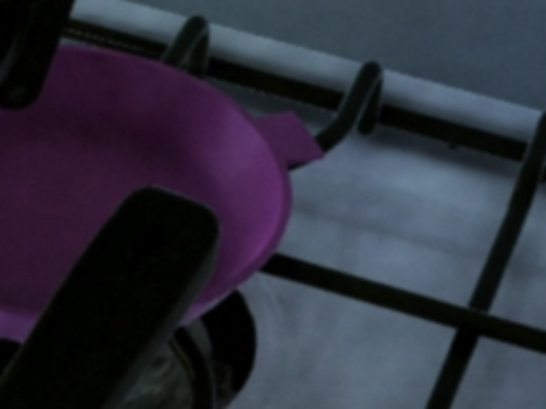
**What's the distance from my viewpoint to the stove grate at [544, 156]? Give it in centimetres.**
87.6 cm

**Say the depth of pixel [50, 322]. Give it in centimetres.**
67.1 cm

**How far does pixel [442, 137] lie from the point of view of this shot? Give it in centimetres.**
92.3 cm

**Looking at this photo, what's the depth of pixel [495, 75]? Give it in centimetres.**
103.4 cm

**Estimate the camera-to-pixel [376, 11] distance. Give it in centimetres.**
103.3 cm

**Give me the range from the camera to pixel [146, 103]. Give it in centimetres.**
85.7 cm

